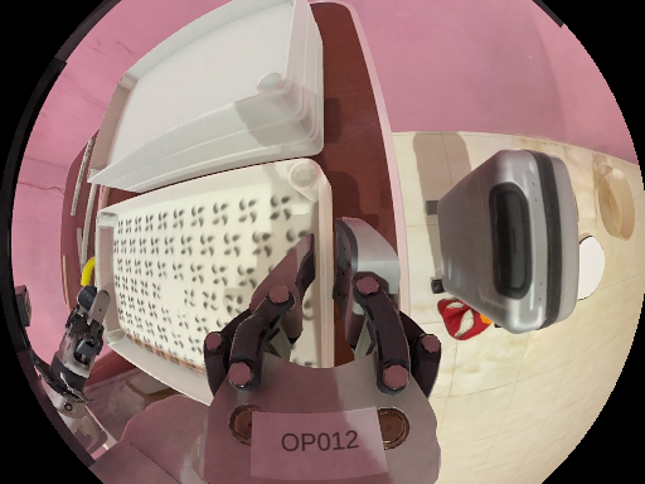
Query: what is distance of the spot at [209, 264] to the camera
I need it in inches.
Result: 6.6 in or so.
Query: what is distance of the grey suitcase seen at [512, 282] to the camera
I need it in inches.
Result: 10.7 in or so.
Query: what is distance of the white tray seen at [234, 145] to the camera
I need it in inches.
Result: 6.7 in or so.
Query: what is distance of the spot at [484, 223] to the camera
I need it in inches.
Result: 14.2 in or so.
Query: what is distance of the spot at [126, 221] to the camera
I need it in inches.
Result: 8.1 in or so.
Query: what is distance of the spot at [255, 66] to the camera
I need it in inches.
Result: 5.7 in or so.
